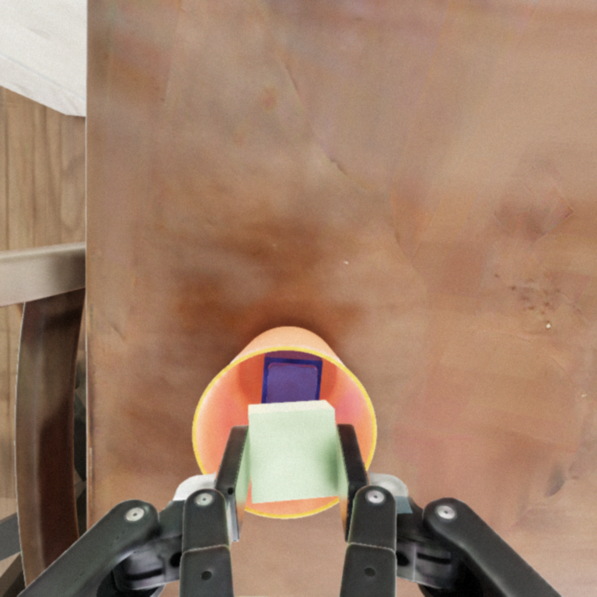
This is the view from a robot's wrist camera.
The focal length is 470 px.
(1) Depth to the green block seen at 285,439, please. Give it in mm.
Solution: 169mm
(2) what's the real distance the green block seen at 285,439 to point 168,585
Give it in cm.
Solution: 20.5cm
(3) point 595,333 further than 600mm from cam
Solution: no
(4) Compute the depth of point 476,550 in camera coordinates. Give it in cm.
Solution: 11.6cm
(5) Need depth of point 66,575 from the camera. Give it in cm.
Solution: 11.0cm
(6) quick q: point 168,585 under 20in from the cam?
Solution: yes
